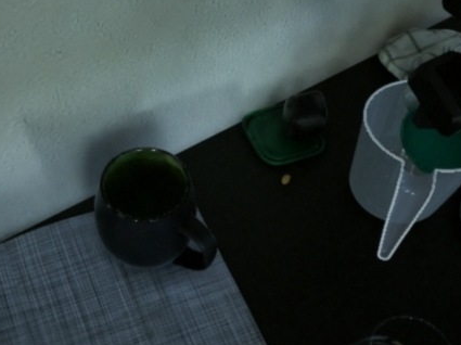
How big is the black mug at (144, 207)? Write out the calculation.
Real size ≈ 11.9 cm
Edges: (122, 152), (167, 263)
Apparent size = √((167 − 122)² + (263 − 152)²) = 120 px
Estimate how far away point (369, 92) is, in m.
0.790
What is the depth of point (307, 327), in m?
0.598
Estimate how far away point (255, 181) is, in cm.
69.9
